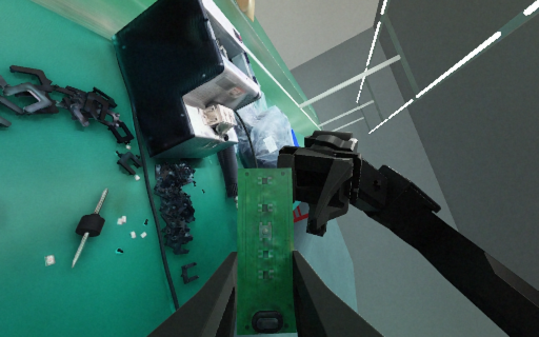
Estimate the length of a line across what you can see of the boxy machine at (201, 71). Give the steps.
Actual size ≈ 19.3 cm
Endpoints: (129, 96), (247, 56)
Size in the image = √((247 − 129)² + (96 − 56)²) = 125 px
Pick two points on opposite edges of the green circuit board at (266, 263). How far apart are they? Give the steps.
Actual size ≈ 7.3 cm
Endpoints: (266, 168), (266, 333)
Size in the image = 333 − 168 = 165 px
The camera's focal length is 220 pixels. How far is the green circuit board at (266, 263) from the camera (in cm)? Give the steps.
Distance = focal length × actual size / size in the image = 220 × 7.3 / 165 = 9.7 cm
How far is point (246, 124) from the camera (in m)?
0.588
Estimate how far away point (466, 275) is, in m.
0.404
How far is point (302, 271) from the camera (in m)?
0.082
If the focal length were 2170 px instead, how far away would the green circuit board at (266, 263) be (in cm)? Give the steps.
Distance = focal length × actual size / size in the image = 2170 × 7.3 / 165 = 96.0 cm
